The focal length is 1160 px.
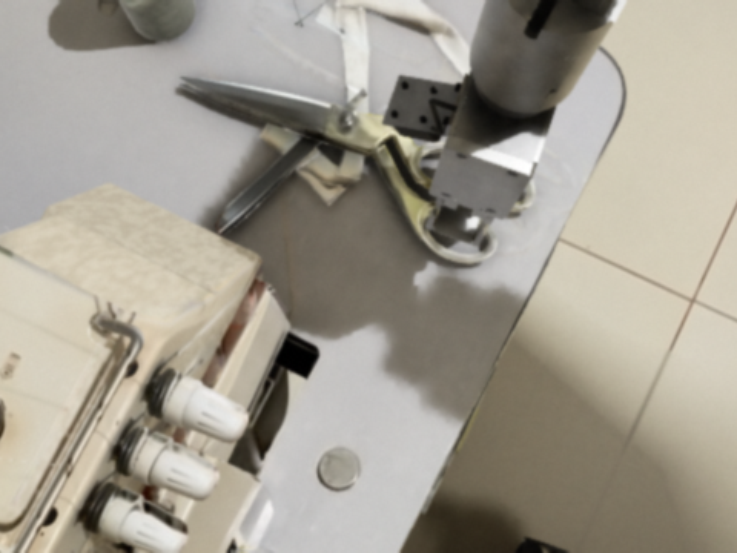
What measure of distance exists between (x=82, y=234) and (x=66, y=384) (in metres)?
0.086

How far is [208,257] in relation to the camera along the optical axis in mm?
599

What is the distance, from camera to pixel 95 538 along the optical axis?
22.13 inches

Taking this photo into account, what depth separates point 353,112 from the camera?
736 millimetres

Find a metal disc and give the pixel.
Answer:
[341,470]

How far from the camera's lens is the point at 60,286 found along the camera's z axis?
0.526 metres

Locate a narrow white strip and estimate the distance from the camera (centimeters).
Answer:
[346,20], 76.7 centimeters

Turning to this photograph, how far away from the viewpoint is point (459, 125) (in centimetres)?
49.7

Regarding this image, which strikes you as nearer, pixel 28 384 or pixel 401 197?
pixel 28 384

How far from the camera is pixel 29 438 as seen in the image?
510mm

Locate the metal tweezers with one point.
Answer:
[284, 163]

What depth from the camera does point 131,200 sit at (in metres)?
0.630

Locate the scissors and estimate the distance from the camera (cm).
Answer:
[269,105], 74.0 cm

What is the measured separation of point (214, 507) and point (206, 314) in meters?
0.124

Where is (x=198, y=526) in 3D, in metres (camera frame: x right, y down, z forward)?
(-0.091, 0.133, 0.619)

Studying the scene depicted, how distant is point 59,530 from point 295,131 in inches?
12.72

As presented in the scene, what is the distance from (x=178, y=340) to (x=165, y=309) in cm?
1.8

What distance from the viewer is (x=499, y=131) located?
0.497 m

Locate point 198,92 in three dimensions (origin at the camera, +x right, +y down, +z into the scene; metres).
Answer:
(-0.110, -0.119, 0.750)

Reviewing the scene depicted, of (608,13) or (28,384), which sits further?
(28,384)

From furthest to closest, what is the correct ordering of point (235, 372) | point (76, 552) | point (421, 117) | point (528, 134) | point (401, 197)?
point (401, 197) → point (235, 372) → point (421, 117) → point (76, 552) → point (528, 134)
